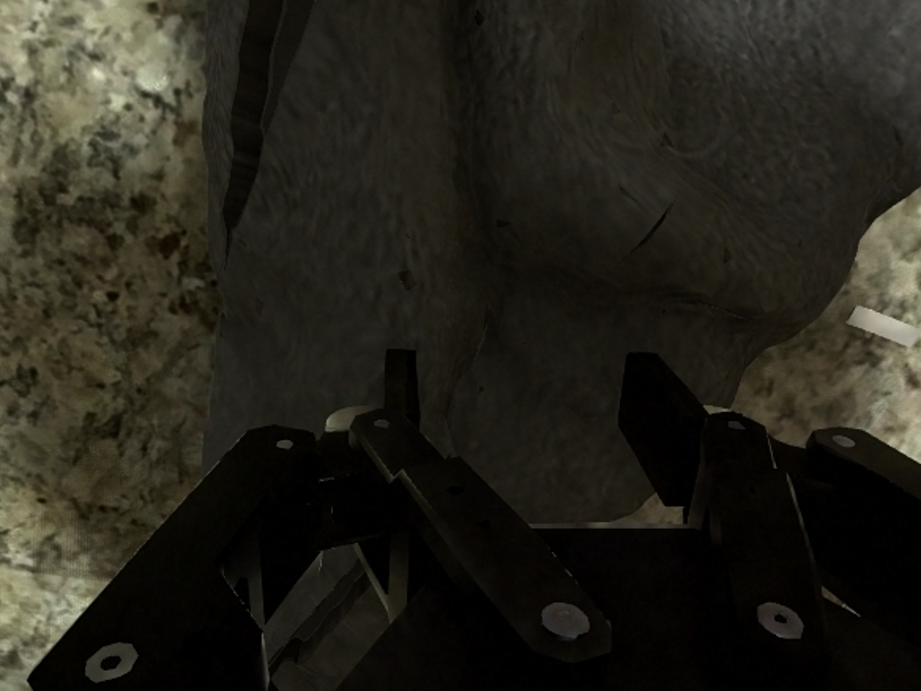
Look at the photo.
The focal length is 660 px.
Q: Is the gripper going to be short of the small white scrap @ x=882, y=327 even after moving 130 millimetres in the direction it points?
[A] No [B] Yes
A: A
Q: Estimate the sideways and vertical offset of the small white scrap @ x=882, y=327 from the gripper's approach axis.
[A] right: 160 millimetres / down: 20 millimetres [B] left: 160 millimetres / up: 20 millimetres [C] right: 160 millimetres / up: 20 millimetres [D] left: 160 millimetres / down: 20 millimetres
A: A
